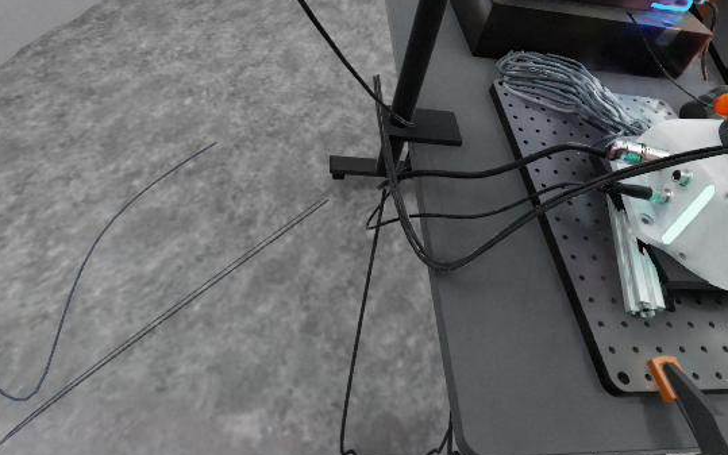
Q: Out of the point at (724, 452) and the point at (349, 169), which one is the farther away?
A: point at (349, 169)
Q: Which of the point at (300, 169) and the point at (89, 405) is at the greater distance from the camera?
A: point at (300, 169)
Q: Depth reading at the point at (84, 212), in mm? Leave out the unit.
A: 1362
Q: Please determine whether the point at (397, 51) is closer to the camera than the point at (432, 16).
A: No
